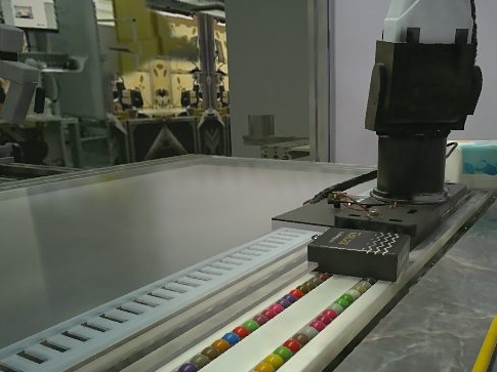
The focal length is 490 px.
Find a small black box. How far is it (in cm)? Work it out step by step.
Location: (331, 257)
Opposite edges: (307, 249), (408, 259)
Size in the image = sqrt((408 - 307)^2 + (259 - 249)^2) = 101 px
Actual size ≈ 6.9 cm
Distance = focal length * actual size / size in the image = 490 * 6.9 / 101 = 33.5 cm
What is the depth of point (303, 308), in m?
0.27
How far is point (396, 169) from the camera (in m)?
0.43
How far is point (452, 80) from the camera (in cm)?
38.9
